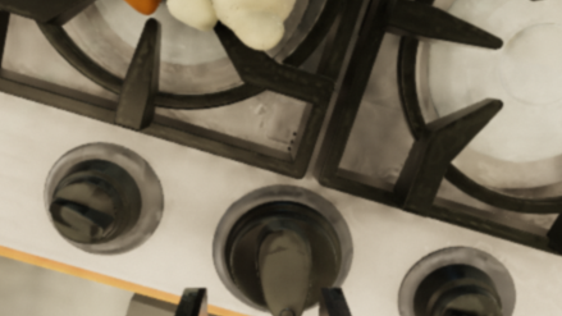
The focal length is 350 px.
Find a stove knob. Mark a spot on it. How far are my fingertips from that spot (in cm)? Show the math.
Where the fingertips would meet: pixel (262, 312), depth ≈ 11.6 cm
Stove knob: pixel (278, 251), depth ≈ 13.3 cm
Forward = object depth − fingertip depth = 13.3 − 11.6 = 1.7 cm
Right of the fingertips ≈ 0.6 cm
Down from the fingertips ≈ -1.3 cm
Total distance = √(forward² + right² + down²) = √(1.7² + 0.6² + (-1.3)²) = 2.2 cm
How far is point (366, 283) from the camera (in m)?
0.156
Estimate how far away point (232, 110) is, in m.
0.145
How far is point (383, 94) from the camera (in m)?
0.143
